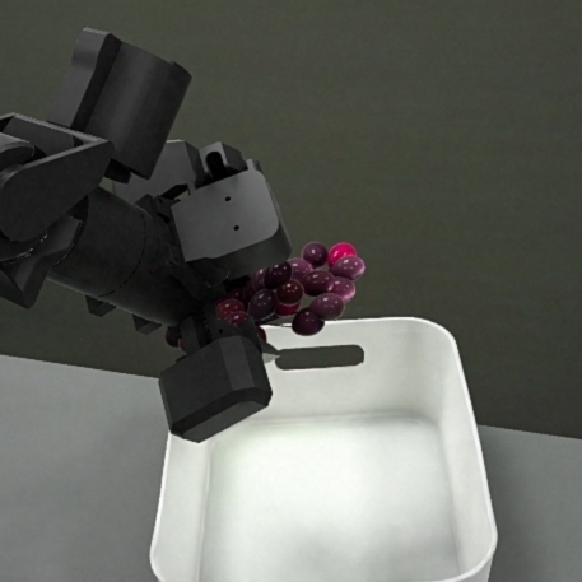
From the camera's viewpoint, is the spot at (327,497) closer in than the spot at (47,29)?
A. No
B. Yes
=> B. Yes
Which is closest to the camera between the spot at (530,308) and the spot at (456,536)?
A. the spot at (456,536)
B. the spot at (530,308)
=> A. the spot at (456,536)
Need depth of the spot at (106,382) from the camera.
A. 64 cm
B. 41 cm
C. 100 cm
D. 26 cm
=> C. 100 cm
How much distance separates the camera from the spot at (515,238)?
A. 308 cm
B. 81 cm
C. 157 cm
=> C. 157 cm
the depth at the spot at (464,214)?
A. 38 cm
B. 18 cm
C. 158 cm
D. 77 cm
=> C. 158 cm
